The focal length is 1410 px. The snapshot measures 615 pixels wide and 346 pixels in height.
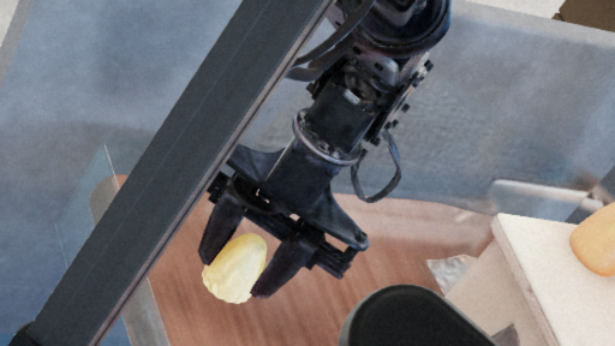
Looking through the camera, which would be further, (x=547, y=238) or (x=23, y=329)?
(x=547, y=238)

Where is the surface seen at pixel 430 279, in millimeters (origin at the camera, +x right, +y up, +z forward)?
(81, -70, 924)

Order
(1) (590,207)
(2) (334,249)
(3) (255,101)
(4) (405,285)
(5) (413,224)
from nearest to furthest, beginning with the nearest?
1. (4) (405,285)
2. (3) (255,101)
3. (2) (334,249)
4. (5) (413,224)
5. (1) (590,207)

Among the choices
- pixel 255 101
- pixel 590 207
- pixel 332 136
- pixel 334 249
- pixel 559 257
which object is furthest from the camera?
pixel 590 207

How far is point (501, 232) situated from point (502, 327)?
55mm

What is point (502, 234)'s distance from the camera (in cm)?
82.3

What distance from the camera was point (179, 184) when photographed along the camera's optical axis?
43.5 cm

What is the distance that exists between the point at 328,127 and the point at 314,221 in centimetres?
5.8

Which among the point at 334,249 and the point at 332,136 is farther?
the point at 334,249

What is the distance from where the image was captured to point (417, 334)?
0.948ft

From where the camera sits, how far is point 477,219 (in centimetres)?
99.9

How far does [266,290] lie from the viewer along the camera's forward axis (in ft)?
2.545

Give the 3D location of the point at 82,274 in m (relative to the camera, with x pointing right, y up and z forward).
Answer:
(-0.073, -0.033, 0.456)

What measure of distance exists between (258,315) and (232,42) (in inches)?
16.59

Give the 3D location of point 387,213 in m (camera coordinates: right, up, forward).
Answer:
(0.054, -0.027, 0.951)

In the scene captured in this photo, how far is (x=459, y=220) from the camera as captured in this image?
98.7 cm

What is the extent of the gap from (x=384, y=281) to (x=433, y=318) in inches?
24.04

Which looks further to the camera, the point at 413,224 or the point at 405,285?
the point at 413,224

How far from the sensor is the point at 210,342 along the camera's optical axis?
2.576 feet

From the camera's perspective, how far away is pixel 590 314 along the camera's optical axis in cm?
80.7

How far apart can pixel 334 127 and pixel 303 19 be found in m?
0.307

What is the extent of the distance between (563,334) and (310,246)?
0.152 metres

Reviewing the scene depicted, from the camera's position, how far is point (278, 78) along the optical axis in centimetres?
42.9
